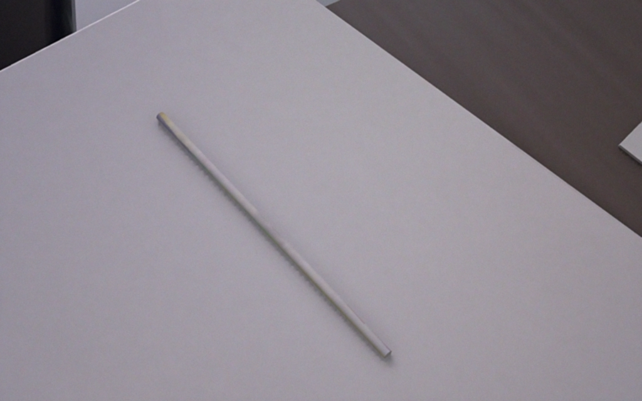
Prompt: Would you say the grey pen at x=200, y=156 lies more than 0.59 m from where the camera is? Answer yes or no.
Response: no

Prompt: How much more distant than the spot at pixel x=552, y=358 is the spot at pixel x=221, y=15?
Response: ~0.081 m

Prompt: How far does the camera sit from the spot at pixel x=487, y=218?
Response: ~0.347 m

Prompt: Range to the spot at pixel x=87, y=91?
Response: ~0.370 m

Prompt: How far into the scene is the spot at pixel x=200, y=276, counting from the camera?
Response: ~0.326 m

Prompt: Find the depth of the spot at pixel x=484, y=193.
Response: ~0.353 m

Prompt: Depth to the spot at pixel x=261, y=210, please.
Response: ~0.343 m

